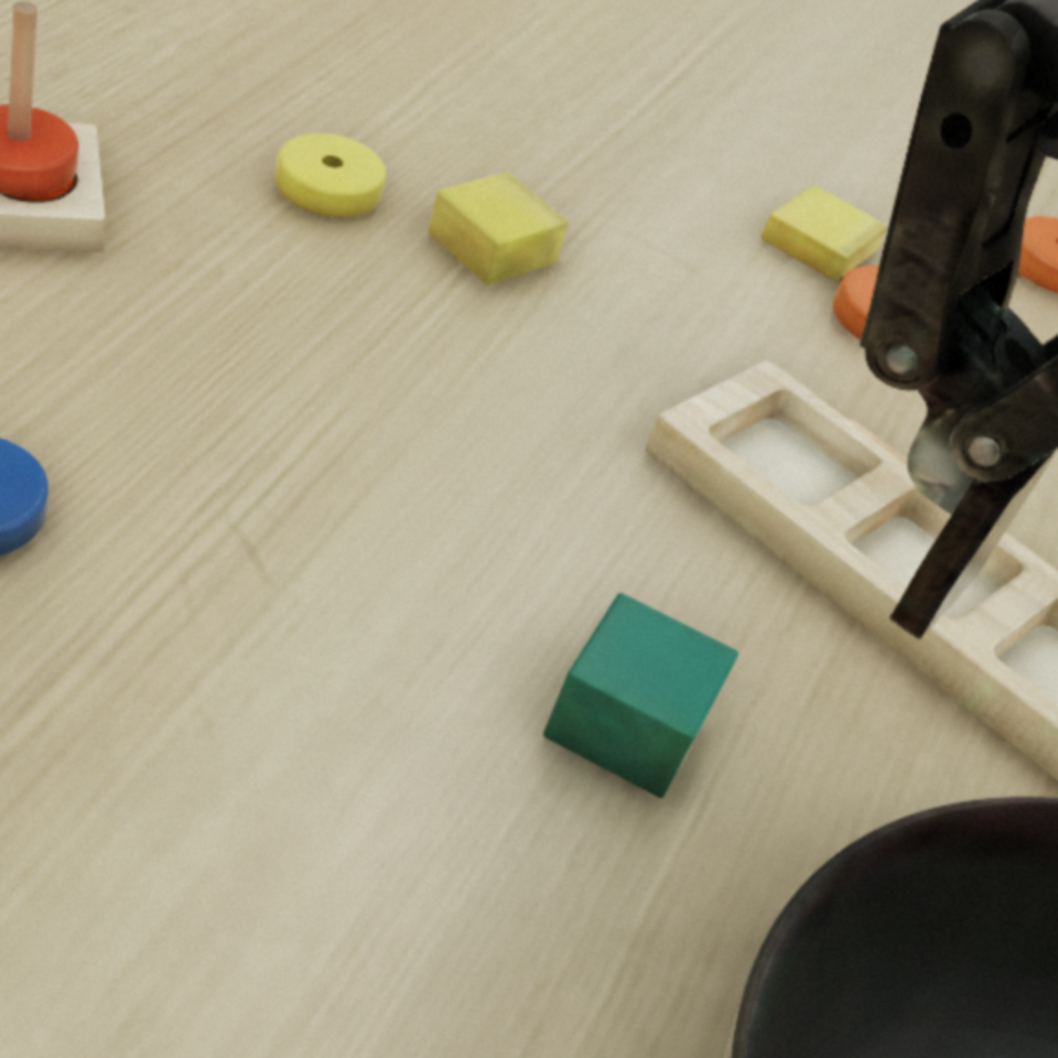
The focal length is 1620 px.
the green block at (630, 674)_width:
0.03 m
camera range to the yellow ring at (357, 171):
0.54 m
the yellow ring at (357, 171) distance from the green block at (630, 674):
0.23 m
